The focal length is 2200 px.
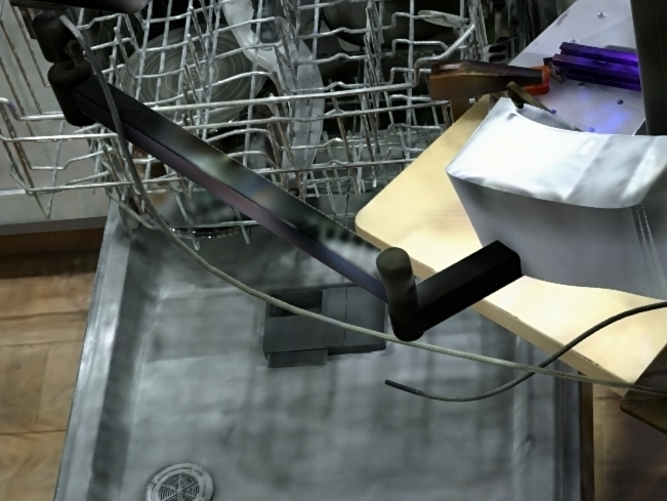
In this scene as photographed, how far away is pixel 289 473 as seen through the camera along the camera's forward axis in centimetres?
247.4

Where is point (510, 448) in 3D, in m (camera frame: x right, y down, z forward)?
(0.197, 0.220, 2.439)

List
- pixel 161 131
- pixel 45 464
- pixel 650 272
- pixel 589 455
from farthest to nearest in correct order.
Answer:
pixel 45 464 → pixel 589 455 → pixel 161 131 → pixel 650 272

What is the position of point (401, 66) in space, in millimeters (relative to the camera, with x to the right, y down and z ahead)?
(91, -249, 2975)

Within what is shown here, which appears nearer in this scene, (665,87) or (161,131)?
(665,87)

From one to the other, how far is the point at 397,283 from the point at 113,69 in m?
0.955

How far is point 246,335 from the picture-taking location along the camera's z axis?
263.6cm

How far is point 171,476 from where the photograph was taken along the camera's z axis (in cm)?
249.6

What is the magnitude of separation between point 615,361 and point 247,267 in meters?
1.078

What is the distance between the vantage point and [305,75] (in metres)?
2.361

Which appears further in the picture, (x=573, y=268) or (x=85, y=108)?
(x=85, y=108)

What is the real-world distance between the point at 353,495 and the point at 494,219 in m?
1.044

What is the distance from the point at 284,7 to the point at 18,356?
82.7cm

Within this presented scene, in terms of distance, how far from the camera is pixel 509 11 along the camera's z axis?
2584 millimetres

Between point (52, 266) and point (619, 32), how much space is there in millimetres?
1299

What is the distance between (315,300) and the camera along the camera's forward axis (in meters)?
2.658

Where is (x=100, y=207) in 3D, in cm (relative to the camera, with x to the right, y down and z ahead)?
(-30.6, -5.7, 289.7)

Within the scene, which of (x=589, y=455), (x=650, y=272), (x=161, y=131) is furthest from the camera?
(x=589, y=455)

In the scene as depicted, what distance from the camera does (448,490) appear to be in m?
2.415

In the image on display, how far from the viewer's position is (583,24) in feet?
6.359

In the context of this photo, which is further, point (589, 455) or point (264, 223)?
point (589, 455)

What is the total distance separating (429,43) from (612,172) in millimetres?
939

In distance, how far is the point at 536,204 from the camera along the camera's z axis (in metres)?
1.397
